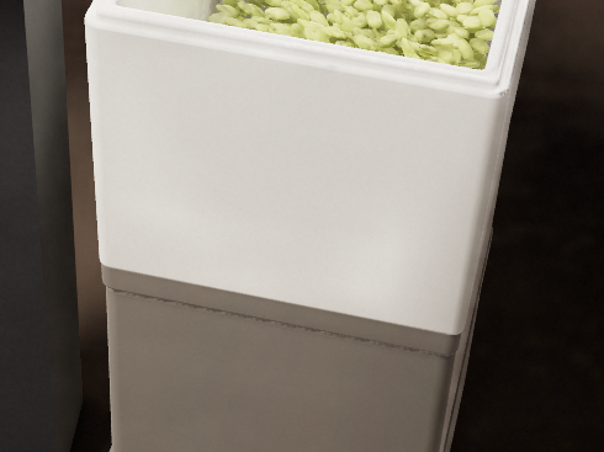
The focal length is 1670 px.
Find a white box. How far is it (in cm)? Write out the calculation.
Position in the image: (318, 201)
Endpoints: (93, 167), (498, 167)
Size in pixels = 498 - 93 = 405 px
Real size ≈ 32.2 cm
Distance from the camera = focal length · real size / size in pixels = 1670 · 32.2 / 405 = 132.8 cm
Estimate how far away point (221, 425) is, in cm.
151.0
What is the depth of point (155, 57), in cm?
124.0
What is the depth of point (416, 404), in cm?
143.4
